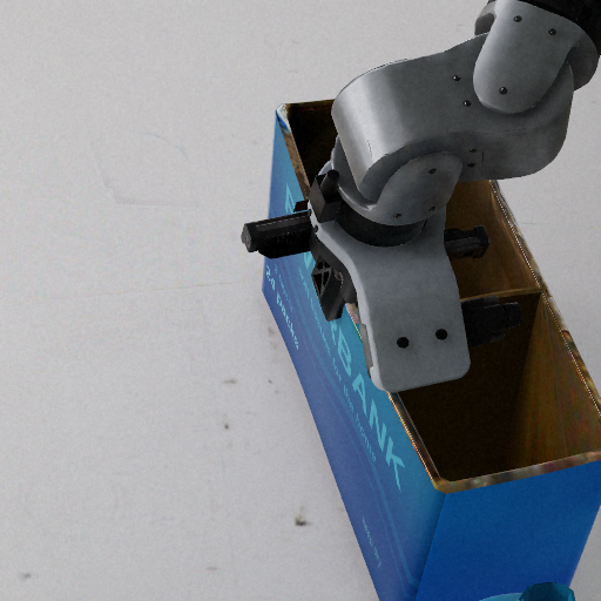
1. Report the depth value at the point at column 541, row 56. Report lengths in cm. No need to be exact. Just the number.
105
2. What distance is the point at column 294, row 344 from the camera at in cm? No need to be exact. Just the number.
134
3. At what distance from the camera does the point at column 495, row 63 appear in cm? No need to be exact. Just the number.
105
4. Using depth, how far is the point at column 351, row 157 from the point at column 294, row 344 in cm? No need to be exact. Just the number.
30
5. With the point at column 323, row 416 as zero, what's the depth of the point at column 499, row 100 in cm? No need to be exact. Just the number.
-26
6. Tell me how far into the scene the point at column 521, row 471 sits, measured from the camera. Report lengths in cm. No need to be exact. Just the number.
113
